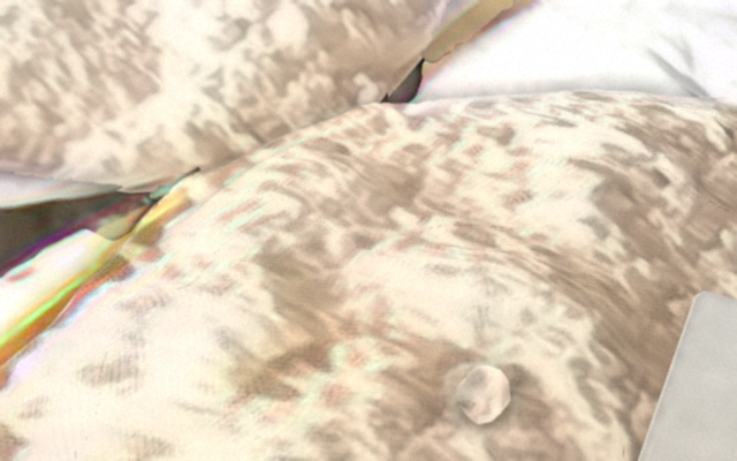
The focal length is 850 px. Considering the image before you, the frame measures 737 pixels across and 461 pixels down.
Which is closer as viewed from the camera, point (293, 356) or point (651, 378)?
point (651, 378)

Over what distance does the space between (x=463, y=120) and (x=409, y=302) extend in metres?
0.193

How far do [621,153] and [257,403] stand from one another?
0.694 feet

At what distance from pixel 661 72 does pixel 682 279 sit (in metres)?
0.230

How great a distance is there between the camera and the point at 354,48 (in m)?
0.529

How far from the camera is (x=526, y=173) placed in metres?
0.408

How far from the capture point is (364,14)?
0.539 m

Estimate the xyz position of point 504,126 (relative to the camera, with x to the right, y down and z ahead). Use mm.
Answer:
(75, -57, 467)

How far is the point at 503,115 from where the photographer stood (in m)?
0.483

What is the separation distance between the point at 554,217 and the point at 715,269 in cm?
6.9

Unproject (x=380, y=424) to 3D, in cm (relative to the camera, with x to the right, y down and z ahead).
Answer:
(0.4, 6.1, 26.5)

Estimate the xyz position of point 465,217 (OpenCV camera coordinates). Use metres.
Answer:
(0.045, -0.006, 0.393)

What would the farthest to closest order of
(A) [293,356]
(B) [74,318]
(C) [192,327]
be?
(B) [74,318], (C) [192,327], (A) [293,356]

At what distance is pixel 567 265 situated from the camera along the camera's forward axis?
0.335 meters

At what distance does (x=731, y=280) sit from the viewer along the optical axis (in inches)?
13.68

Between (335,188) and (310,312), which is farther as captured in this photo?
(335,188)

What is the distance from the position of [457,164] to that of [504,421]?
0.202 metres

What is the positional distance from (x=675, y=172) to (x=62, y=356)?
28.7 centimetres

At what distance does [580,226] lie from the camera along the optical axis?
0.359 meters

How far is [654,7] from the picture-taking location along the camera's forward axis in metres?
0.567

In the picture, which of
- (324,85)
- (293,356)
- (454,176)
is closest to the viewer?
(293,356)

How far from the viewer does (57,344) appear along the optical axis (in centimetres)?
38.2

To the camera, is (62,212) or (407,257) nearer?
(407,257)
